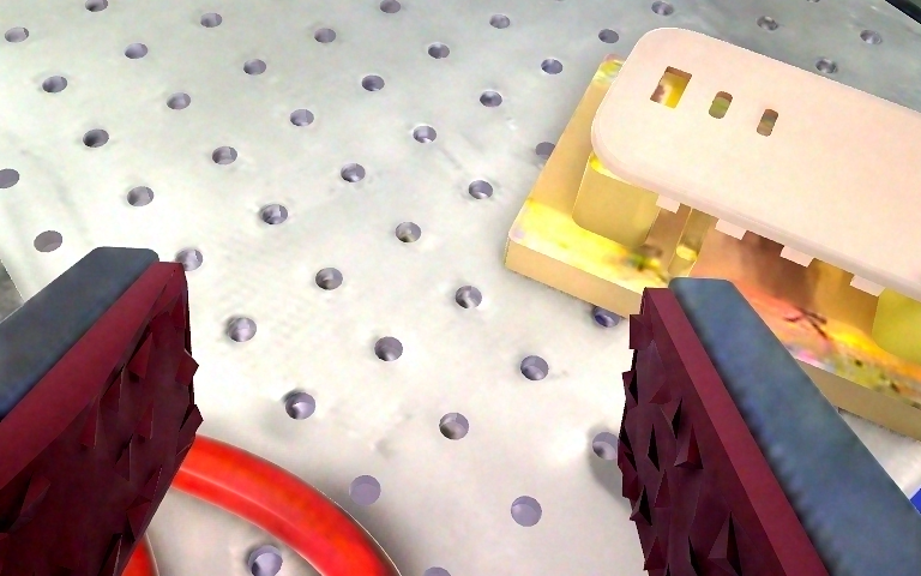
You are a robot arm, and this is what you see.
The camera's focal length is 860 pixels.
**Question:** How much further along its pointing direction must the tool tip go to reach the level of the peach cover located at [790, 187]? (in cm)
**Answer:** 11 cm

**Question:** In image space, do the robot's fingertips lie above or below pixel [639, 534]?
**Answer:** above

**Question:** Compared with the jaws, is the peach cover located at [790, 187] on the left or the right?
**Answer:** right

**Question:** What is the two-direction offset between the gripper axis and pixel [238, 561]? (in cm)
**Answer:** 4 cm left; 8 cm down

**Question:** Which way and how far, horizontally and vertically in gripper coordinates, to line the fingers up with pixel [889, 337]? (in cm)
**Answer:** 10 cm right; 5 cm down

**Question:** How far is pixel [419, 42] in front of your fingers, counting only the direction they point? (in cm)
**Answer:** 20 cm

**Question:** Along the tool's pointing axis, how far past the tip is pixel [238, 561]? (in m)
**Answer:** 0.07 m

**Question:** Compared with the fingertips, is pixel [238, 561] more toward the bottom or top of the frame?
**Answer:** bottom

